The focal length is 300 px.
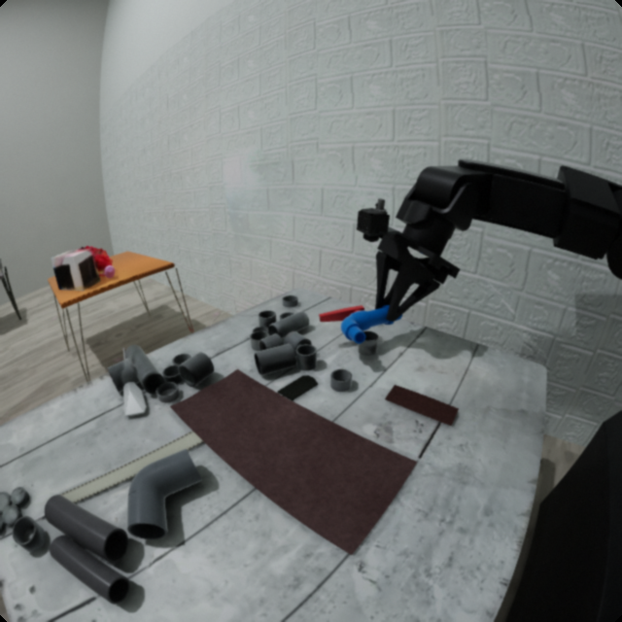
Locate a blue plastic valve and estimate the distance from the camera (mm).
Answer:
(350,323), 343 mm

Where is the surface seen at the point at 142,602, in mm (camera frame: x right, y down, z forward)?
(-111, 191, 106)

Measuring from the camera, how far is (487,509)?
17.0 centimetres

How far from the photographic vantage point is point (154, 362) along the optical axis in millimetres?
365

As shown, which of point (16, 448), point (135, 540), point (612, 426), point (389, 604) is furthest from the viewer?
point (612, 426)

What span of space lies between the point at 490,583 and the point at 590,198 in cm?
40.7

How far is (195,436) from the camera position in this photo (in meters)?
0.251

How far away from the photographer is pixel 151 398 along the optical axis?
0.299 metres

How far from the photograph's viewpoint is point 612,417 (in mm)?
247

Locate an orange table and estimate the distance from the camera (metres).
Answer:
[136, 267], 0.806 metres

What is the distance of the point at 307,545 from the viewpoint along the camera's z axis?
0.162m

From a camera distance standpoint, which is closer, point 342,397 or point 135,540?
point 135,540

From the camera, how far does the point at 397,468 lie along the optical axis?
0.716 feet

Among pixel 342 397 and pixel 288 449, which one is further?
pixel 342 397

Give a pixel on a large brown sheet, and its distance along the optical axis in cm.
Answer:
[354, 467], 22.3 cm

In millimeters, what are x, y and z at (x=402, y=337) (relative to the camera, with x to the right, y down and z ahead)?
(132, 38, 415)

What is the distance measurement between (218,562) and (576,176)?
557 mm

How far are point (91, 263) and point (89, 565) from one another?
2.561 ft

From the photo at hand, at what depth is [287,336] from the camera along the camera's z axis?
0.378 metres

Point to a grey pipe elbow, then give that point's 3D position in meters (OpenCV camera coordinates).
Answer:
[154, 486], at (-0.116, 0.130, 0.174)
